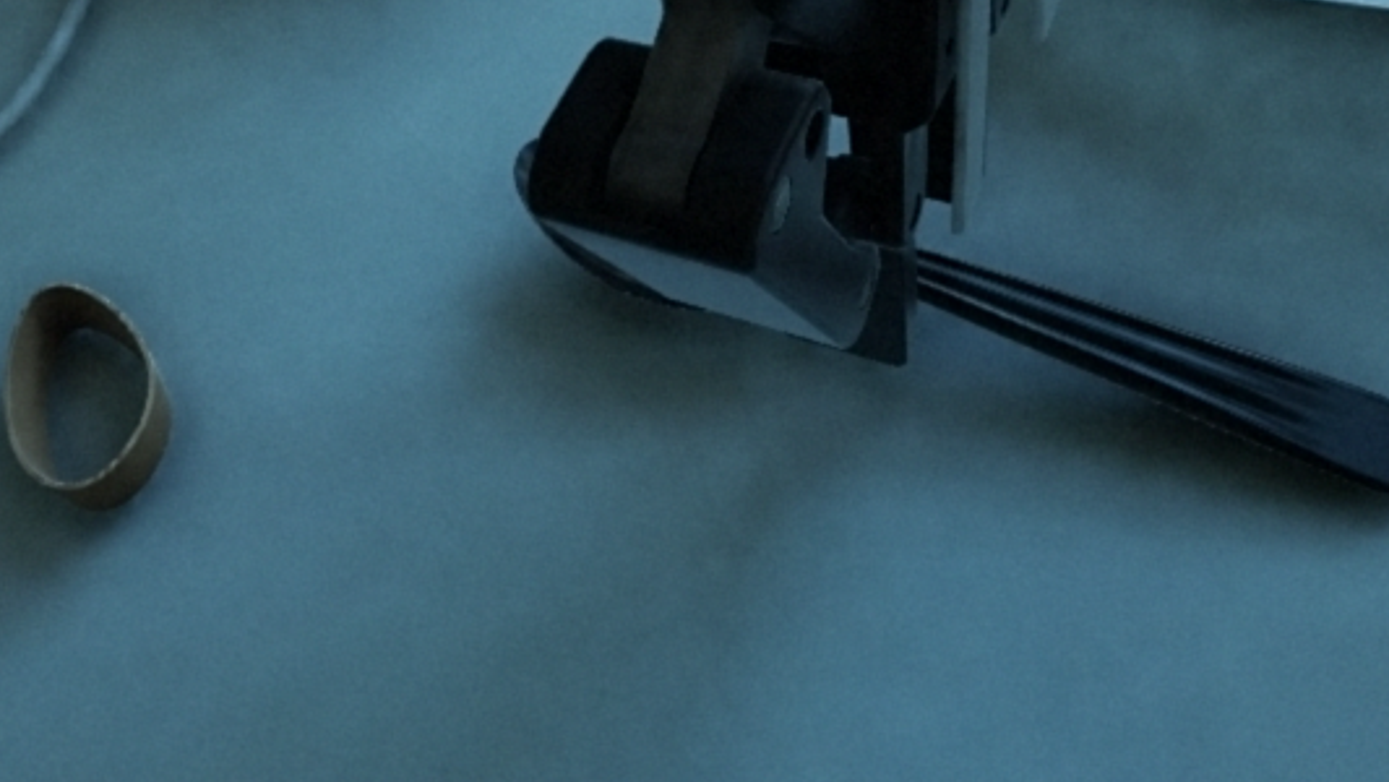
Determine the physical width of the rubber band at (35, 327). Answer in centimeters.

It measures about 2.9 centimetres.

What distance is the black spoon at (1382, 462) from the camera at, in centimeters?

The depth is 23.3 centimetres.

